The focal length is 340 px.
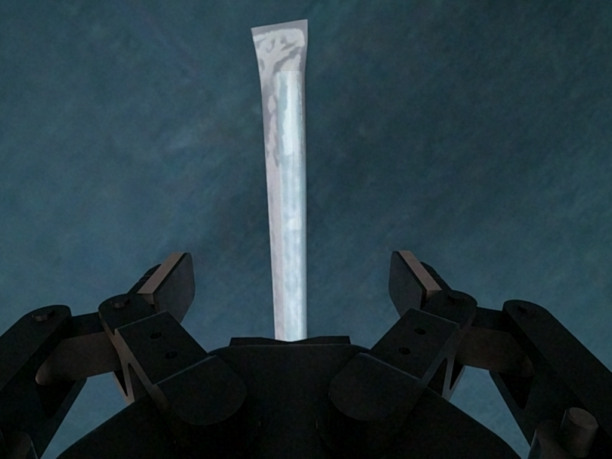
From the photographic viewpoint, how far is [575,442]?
0.212 ft

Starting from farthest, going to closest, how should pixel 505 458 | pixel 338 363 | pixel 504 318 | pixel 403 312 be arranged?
pixel 403 312, pixel 504 318, pixel 338 363, pixel 505 458

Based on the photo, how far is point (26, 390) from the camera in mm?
78

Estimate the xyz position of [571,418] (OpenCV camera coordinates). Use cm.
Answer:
(5.0, 3.5, 6.5)

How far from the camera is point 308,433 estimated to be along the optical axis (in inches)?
2.45

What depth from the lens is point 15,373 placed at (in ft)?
0.245

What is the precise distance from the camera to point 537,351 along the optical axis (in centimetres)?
8.3

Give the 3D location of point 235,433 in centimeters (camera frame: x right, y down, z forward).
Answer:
(-1.2, 3.4, 5.8)

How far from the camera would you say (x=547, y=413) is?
7.9 cm

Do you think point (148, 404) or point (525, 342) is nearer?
point (148, 404)

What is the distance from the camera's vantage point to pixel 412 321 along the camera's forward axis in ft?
0.280

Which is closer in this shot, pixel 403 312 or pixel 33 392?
pixel 33 392

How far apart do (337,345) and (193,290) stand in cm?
8.4

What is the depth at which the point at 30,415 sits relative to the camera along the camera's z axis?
0.079m

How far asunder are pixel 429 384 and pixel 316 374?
0.033 metres

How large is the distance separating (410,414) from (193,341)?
0.048 m

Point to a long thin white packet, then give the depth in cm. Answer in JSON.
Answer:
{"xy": [285, 40], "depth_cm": 13.8}
